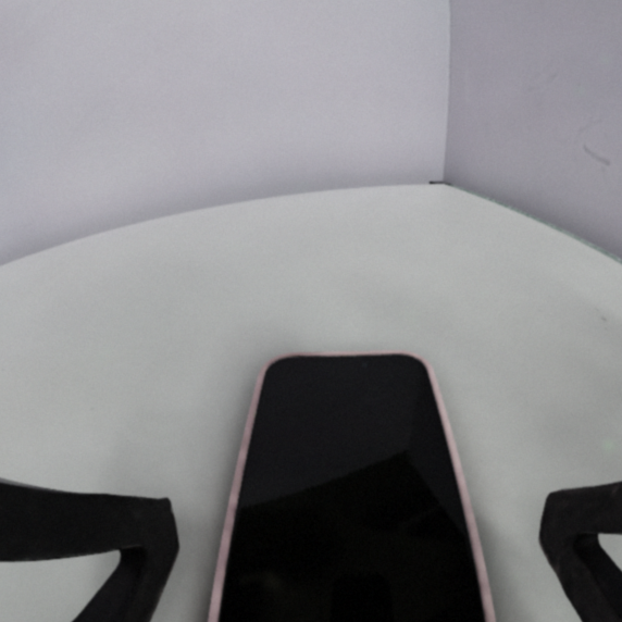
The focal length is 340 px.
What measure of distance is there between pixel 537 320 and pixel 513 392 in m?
0.076

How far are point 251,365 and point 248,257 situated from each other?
13.9cm

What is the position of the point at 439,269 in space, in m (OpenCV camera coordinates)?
(0.100, -0.033, 0.247)

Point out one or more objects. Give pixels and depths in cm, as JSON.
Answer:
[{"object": "pink phone case", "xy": [482, 569], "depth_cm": 6.4}]

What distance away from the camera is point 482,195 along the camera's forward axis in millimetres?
490

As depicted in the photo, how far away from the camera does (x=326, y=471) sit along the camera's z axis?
0.332 feet

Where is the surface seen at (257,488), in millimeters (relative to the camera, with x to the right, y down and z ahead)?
(-18, 57, 97)

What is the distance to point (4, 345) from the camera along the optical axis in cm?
19.0

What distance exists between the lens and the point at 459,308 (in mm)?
200

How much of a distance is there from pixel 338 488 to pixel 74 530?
3.10 inches

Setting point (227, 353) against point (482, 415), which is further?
point (227, 353)

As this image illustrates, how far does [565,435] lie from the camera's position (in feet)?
0.360

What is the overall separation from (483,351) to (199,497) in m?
0.153

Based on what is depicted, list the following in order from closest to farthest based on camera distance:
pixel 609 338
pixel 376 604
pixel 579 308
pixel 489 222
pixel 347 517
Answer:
pixel 376 604, pixel 347 517, pixel 609 338, pixel 579 308, pixel 489 222

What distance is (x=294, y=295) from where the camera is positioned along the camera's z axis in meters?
0.223

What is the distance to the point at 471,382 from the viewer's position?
145mm

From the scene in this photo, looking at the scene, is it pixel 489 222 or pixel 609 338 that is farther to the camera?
pixel 489 222

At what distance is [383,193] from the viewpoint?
0.466 metres
